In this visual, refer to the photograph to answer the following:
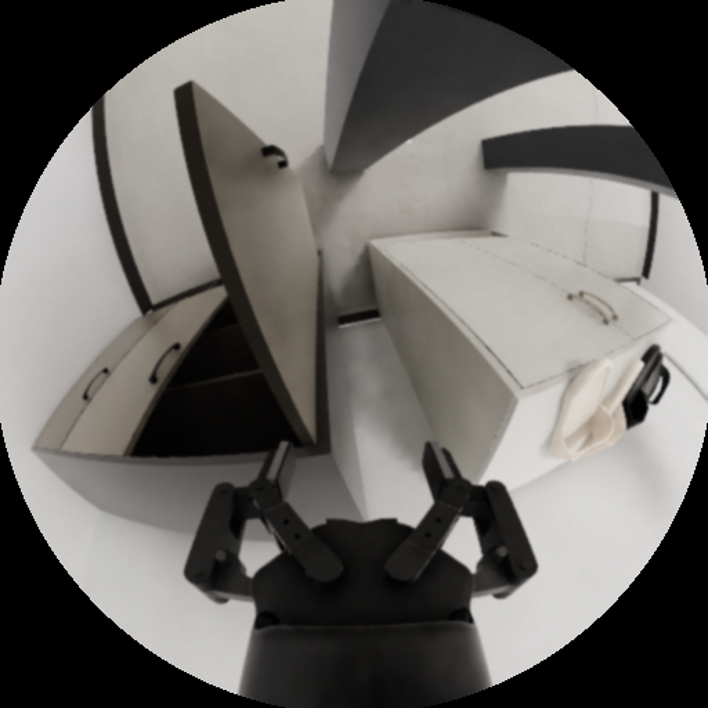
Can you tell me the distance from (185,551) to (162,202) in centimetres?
120.0

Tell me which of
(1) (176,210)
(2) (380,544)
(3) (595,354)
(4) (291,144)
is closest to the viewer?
(2) (380,544)

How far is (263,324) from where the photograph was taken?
14.6cm

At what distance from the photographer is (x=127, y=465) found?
0.20 m

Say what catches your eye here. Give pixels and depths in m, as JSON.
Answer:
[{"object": "black slipper", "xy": [631, 401], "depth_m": 0.287}, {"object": "white slipper", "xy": [599, 422], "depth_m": 0.243}]

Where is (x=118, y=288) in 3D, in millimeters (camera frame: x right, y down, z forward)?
(-997, -278, 686)

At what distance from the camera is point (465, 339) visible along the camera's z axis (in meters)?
0.30

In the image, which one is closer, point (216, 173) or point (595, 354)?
point (216, 173)

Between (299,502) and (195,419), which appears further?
(195,419)

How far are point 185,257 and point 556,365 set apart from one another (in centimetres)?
120.8

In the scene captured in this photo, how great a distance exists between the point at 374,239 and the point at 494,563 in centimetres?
100.8

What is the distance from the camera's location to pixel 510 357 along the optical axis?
24.6cm

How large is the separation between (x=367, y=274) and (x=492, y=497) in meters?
0.99

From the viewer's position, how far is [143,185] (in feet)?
1.98

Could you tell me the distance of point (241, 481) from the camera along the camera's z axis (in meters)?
0.22

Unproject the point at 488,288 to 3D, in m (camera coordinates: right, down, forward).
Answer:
(0.250, -0.122, 0.403)

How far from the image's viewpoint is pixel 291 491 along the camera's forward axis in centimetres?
23.8

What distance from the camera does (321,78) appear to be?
50.1cm
